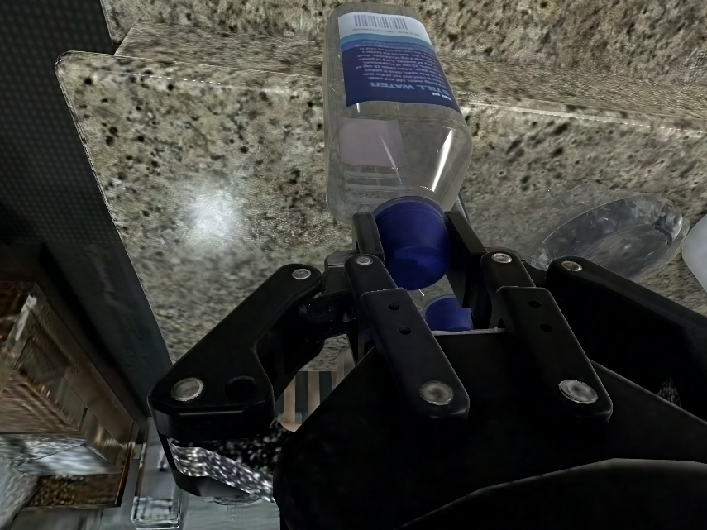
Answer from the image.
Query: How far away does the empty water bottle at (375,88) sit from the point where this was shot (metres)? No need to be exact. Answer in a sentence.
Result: The camera is separated from the empty water bottle at (375,88) by 0.18 metres.
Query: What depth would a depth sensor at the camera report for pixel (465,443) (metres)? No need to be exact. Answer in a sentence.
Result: The estimated depth of pixel (465,443) from the camera is 0.07 metres.
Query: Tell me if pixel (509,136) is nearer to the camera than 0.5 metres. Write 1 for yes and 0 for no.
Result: 1
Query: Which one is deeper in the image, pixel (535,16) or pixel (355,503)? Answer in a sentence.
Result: Of pixel (355,503) and pixel (535,16), the camera is farther from pixel (535,16).
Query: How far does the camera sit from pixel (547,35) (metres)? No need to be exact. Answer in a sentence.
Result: The distance between the camera and pixel (547,35) comes out to 0.42 metres.
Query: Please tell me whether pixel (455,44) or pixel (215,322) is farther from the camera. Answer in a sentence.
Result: Of pixel (455,44) and pixel (215,322), the more distant from the viewpoint is pixel (215,322).
